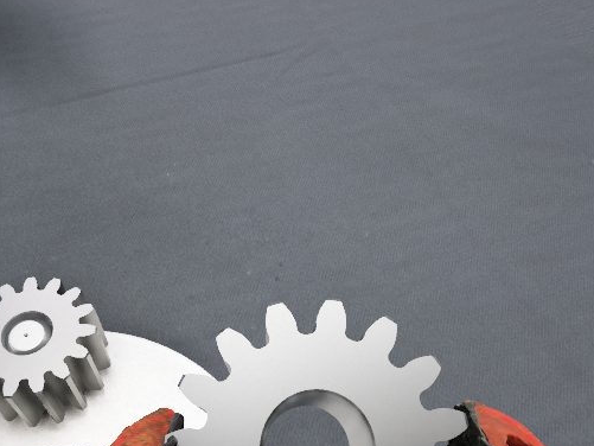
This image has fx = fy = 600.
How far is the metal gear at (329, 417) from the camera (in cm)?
8.3
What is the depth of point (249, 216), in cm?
26.4
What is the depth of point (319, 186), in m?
0.28
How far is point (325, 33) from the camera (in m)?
0.34
